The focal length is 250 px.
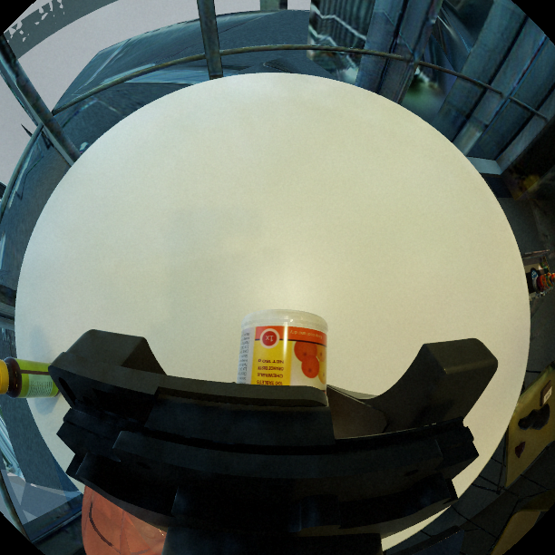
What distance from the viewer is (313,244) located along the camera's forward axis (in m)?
0.295

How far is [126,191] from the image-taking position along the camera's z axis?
1.059 ft

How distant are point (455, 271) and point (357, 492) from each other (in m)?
0.353

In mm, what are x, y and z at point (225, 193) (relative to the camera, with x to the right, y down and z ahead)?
(-70, -113, 319)

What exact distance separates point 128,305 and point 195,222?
135 millimetres

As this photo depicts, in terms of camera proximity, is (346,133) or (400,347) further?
(346,133)

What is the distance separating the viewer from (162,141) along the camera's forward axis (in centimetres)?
36.0

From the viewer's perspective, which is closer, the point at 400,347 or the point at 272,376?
the point at 272,376

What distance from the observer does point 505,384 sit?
0.231 metres

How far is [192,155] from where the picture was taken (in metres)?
0.345

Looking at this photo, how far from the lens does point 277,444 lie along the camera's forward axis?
0.030 meters

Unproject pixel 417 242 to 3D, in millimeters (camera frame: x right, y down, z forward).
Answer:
(190, -47, 300)

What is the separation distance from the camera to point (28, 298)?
10.27 inches

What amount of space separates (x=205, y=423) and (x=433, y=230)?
1.222 feet

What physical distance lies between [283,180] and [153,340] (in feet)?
0.870

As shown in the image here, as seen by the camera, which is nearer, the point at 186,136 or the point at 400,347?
the point at 400,347

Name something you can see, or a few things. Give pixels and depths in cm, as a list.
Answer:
- yellow seat [525, 399]: 51.4 cm

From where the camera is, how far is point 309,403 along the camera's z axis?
0.120ft
